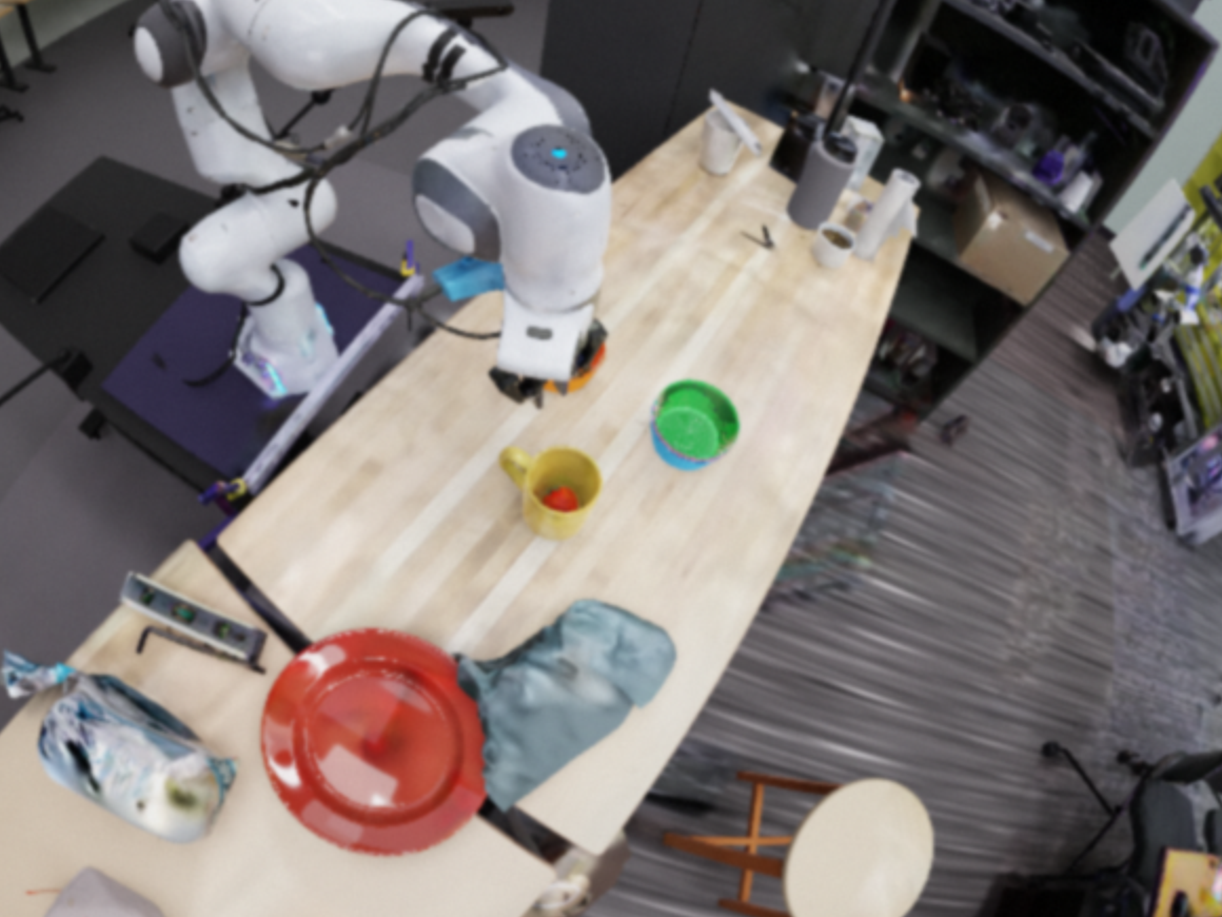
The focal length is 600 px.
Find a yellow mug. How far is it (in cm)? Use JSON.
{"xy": [557, 525], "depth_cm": 66.6}
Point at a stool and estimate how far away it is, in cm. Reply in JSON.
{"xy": [860, 852], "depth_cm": 74.3}
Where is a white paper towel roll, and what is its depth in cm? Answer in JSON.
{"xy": [883, 220], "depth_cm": 103.1}
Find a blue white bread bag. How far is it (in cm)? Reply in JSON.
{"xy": [114, 726], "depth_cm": 42.1}
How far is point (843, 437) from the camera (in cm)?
205.0
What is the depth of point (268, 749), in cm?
50.3
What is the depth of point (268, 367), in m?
0.947
